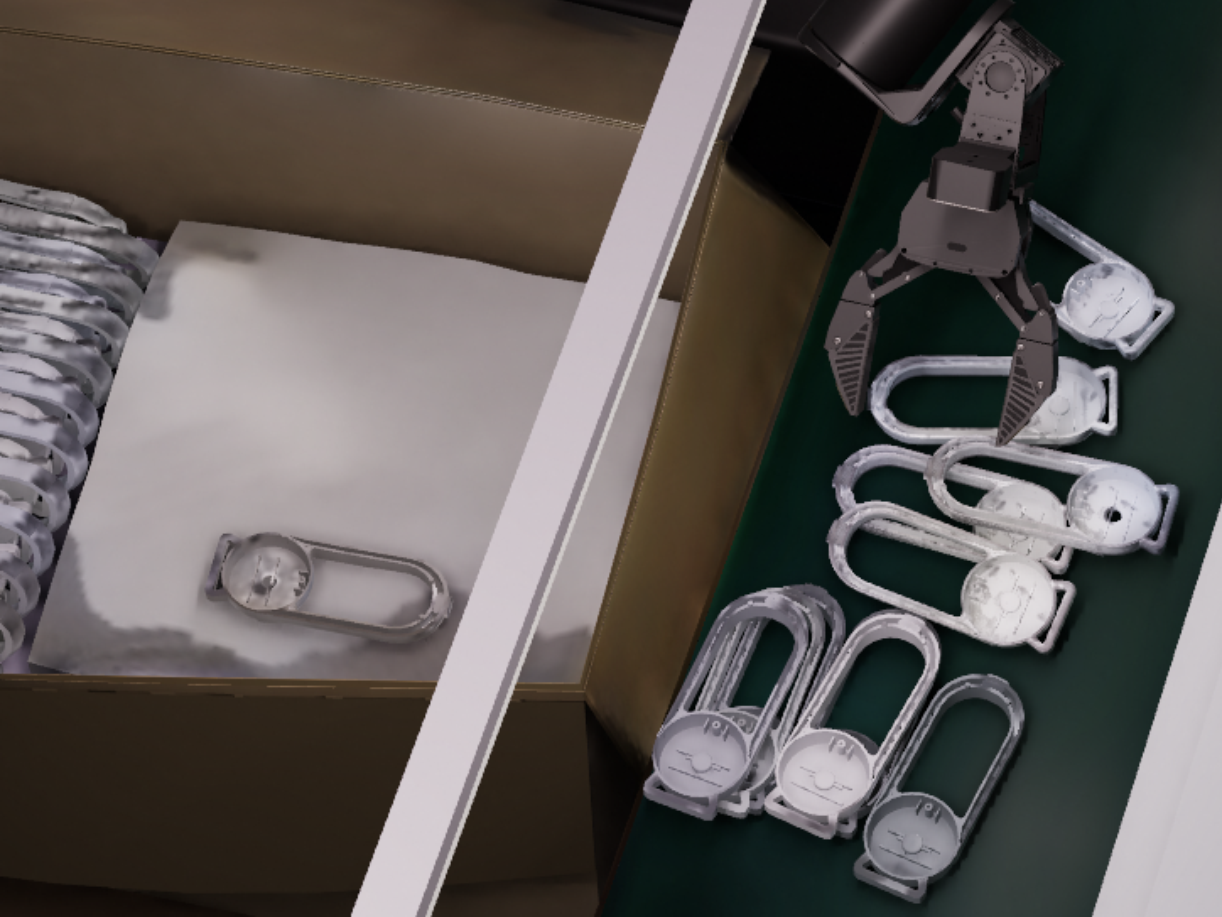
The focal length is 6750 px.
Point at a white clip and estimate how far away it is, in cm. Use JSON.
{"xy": [925, 830], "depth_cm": 443.8}
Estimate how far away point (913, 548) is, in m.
4.55
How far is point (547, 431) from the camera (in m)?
3.38
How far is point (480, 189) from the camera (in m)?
4.78
